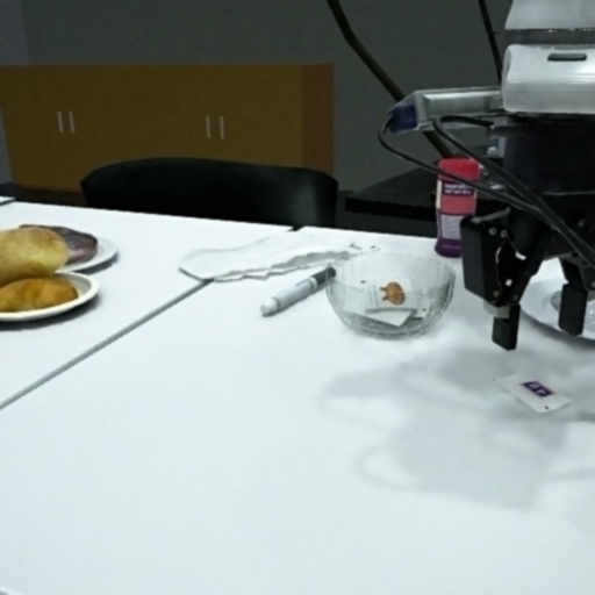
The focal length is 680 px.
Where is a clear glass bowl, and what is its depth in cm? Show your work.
Pixel: (342, 292)
Endpoints: (326, 295), (452, 295)
Size in the image = 452 - 326 = 126 px
Physical size ≈ 11.6 cm
Depth = focal length * physical size / size in the image = 680 * 11.6 / 126 = 62.6 cm
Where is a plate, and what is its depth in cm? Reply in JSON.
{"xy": [87, 282], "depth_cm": 76.5}
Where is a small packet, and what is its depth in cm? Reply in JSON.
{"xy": [528, 385], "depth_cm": 54.5}
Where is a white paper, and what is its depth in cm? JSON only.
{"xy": [245, 258], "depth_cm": 87.4}
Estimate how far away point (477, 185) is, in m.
0.446
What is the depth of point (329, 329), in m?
0.663
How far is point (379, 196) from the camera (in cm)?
120.4
